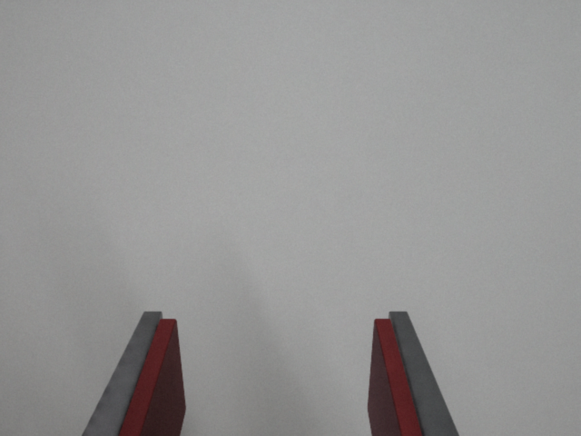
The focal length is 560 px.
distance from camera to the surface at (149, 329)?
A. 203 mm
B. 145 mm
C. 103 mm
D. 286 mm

C.

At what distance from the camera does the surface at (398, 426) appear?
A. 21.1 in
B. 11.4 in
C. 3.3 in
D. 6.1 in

C.

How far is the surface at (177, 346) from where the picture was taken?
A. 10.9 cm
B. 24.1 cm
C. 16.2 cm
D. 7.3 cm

A.

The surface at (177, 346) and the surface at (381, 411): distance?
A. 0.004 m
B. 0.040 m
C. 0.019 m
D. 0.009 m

B.

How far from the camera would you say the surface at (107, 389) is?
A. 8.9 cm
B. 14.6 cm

A.

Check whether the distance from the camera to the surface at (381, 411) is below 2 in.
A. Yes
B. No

B.

